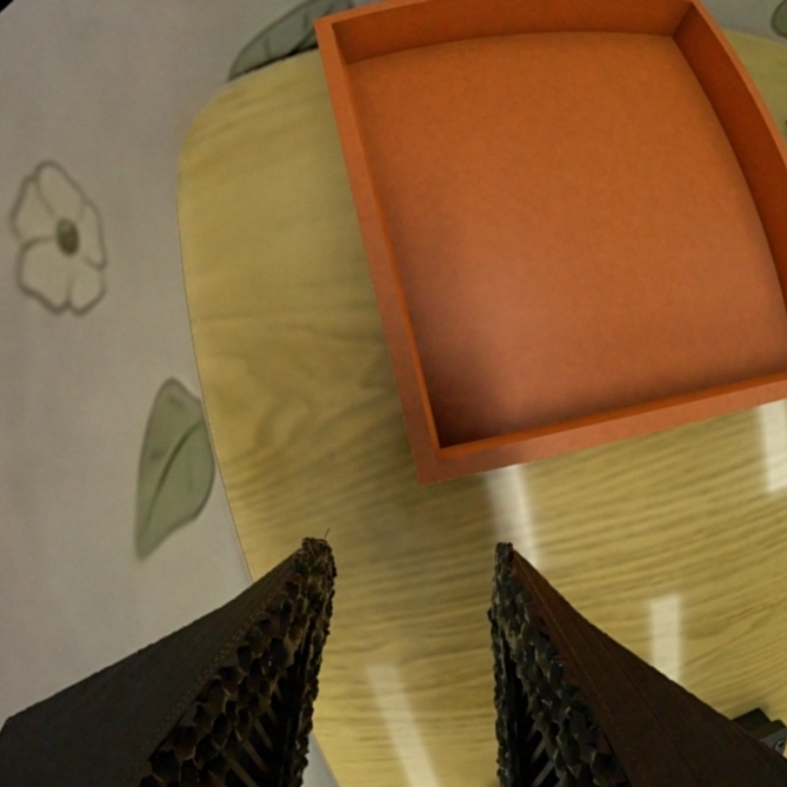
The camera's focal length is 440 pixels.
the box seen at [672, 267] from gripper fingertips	182 millimeters
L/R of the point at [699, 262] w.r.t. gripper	right
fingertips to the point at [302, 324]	139 millimeters
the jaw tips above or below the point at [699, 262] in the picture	below
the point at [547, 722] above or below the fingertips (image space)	below
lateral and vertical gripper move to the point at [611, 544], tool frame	right 91 millimeters, then down 65 millimeters
